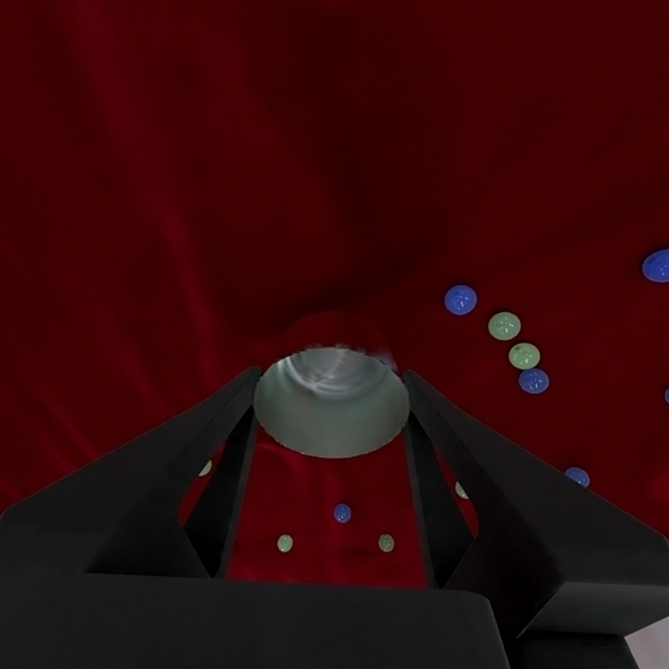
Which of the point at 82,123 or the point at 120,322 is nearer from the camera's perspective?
the point at 82,123

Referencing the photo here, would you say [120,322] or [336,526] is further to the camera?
[336,526]

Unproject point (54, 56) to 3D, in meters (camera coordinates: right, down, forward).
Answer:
(-0.095, -0.093, 0.105)

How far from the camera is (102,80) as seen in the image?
0.356 feet

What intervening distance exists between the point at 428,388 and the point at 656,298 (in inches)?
5.58

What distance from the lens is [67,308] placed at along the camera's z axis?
0.16m

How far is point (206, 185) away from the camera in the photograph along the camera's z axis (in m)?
0.13

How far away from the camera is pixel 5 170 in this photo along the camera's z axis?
0.12 m

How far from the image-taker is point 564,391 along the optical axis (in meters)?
0.19

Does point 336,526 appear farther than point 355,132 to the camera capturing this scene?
Yes

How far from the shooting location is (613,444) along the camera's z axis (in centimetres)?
21.3

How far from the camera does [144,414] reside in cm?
20.0

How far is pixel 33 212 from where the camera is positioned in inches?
5.19

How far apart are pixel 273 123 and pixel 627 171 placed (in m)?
0.14

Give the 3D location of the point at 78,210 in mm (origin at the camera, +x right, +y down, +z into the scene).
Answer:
(-110, -53, 131)

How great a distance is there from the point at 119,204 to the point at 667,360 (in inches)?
11.18

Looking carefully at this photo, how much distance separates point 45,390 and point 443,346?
24.4 cm
